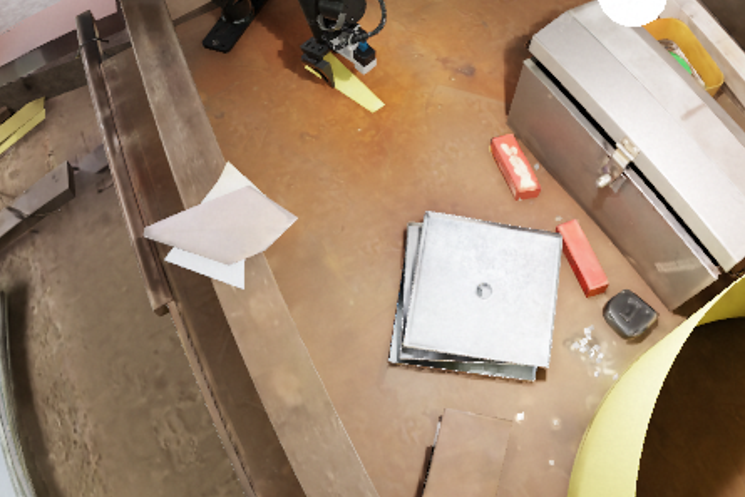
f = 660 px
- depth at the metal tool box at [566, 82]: 95 cm
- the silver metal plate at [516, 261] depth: 107 cm
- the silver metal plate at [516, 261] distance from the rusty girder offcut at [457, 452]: 34 cm
